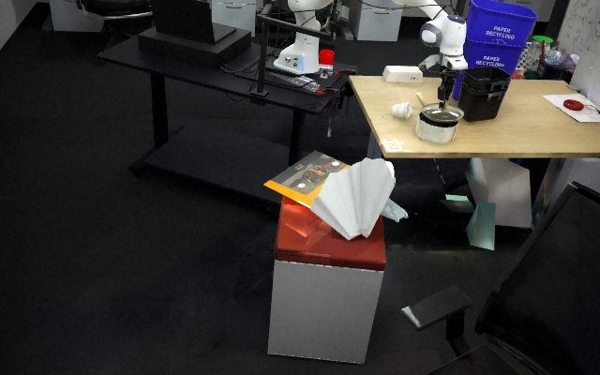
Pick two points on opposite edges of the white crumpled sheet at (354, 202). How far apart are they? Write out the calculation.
Actual size ≈ 29.3 cm
Edges: (320, 217), (394, 185)
Size in the image = √((394 − 320)² + (217 − 185)²) = 81 px
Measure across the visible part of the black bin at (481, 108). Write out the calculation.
Actual size ≈ 18.4 cm
Edges: (458, 100), (500, 105)
Size in the image = √((500 − 458)² + (105 − 100)²) = 42 px
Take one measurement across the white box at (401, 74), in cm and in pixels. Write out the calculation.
Actual size ≈ 19.6 cm
Edges: (382, 74), (422, 74)
Size in the image = 422 − 382 = 40 px
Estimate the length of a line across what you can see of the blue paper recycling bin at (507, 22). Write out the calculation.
Actual size ≈ 27.7 cm
Edges: (467, 18), (532, 26)
Size in the image = √((532 − 467)² + (26 − 18)²) = 65 px
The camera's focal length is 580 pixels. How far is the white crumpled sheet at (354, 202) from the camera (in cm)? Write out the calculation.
Depth = focal length × actual size / size in the image = 580 × 29.3 / 81 = 209.8 cm
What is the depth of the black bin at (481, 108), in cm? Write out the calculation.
Depth = focal length × actual size / size in the image = 580 × 18.4 / 42 = 254.1 cm
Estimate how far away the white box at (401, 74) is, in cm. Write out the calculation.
Depth = focal length × actual size / size in the image = 580 × 19.6 / 40 = 284.2 cm
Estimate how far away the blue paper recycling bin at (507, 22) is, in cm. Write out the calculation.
Depth = focal length × actual size / size in the image = 580 × 27.7 / 65 = 247.2 cm
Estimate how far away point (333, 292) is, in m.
2.10
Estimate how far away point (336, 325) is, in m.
2.20
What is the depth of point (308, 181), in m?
2.31
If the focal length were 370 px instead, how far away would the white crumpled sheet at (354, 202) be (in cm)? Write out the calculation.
Depth = focal length × actual size / size in the image = 370 × 29.3 / 81 = 133.8 cm
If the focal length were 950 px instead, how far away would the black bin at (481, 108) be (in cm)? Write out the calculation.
Depth = focal length × actual size / size in the image = 950 × 18.4 / 42 = 416.2 cm
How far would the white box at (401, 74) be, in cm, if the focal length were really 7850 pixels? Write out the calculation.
Depth = focal length × actual size / size in the image = 7850 × 19.6 / 40 = 3846.5 cm
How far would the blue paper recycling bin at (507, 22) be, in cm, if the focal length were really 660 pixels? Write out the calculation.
Depth = focal length × actual size / size in the image = 660 × 27.7 / 65 = 281.3 cm
